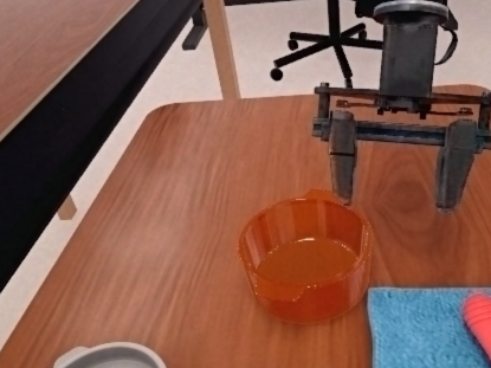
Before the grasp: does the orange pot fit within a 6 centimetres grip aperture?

No

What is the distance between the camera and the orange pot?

Roughly 36.5 centimetres.

